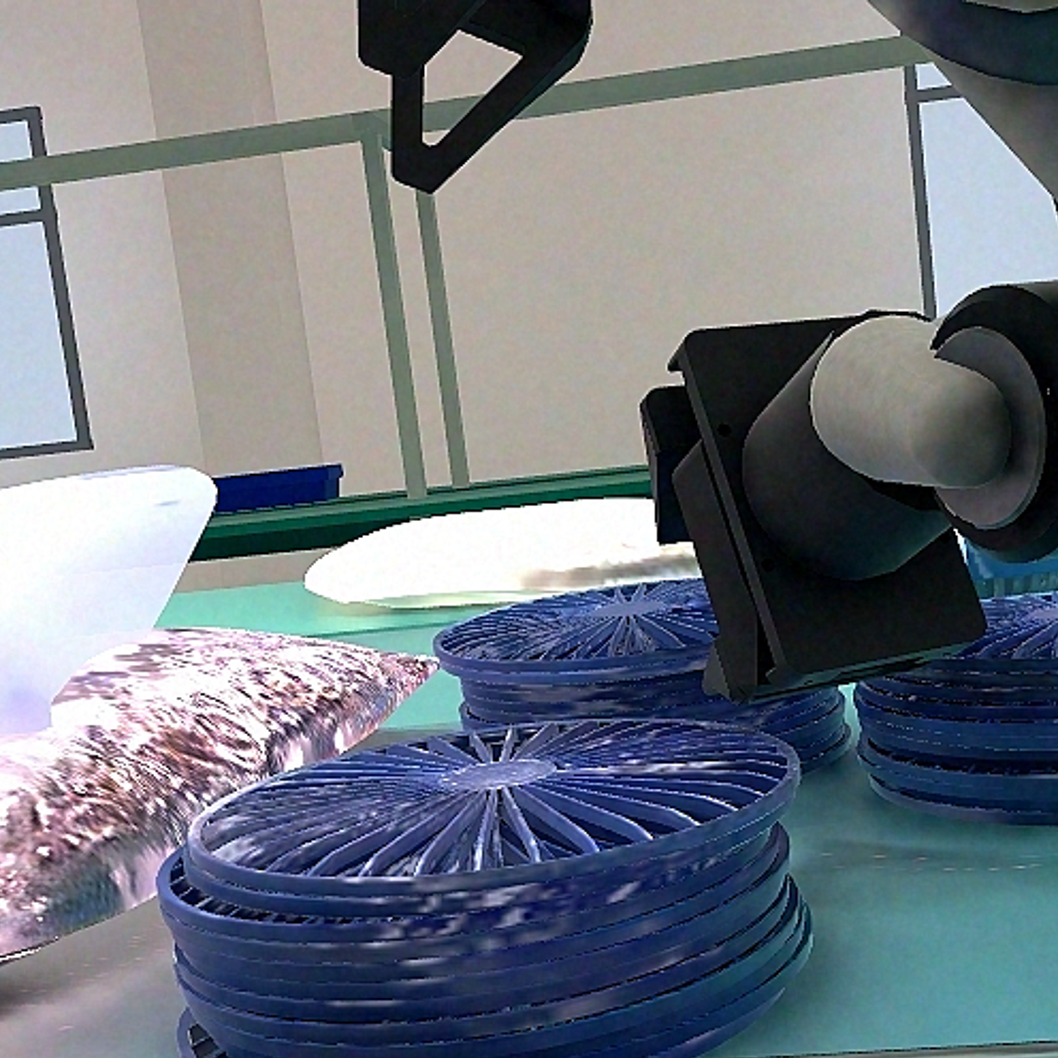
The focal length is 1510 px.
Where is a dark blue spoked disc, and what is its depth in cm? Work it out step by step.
Position in the image: (350, 818)
Endpoints: (187, 846), (799, 769)
Size in pixels = sqrt((799 - 187)^2 + (846 - 769)^2) = 617 px
Actual size: about 14.1 cm
Depth = focal length * actual size / size in pixels = 1510 * 14.1 / 617 = 34.5 cm
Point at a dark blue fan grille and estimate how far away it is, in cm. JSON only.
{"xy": [1018, 621], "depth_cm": 50.6}
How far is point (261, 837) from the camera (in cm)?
33.7
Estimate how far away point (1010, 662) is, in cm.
45.2
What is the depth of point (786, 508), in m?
0.392
